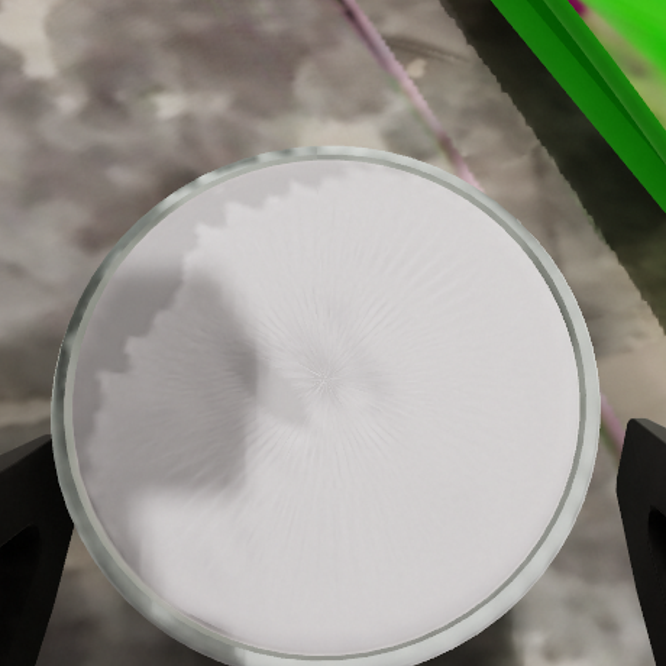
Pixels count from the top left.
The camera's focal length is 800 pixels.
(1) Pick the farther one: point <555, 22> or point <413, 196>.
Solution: That would be point <555, 22>.
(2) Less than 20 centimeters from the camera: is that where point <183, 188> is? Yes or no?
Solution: yes
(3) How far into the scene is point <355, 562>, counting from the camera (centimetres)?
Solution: Its depth is about 10.4 centimeters.
